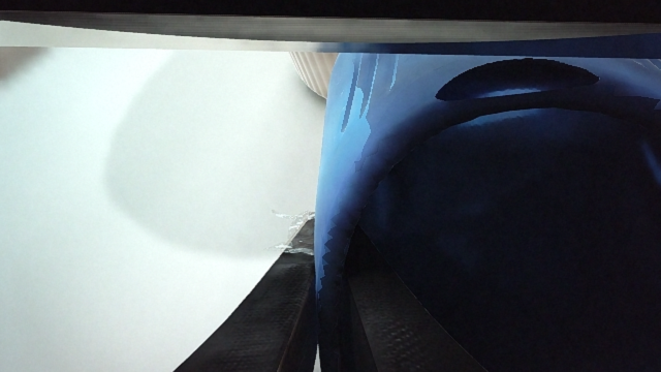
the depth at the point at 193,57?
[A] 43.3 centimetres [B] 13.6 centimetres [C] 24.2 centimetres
[A] 43.3 centimetres

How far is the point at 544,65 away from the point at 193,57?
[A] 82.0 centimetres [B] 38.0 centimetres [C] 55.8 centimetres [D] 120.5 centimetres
[B] 38.0 centimetres

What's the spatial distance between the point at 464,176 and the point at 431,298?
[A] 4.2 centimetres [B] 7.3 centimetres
[A] 4.2 centimetres

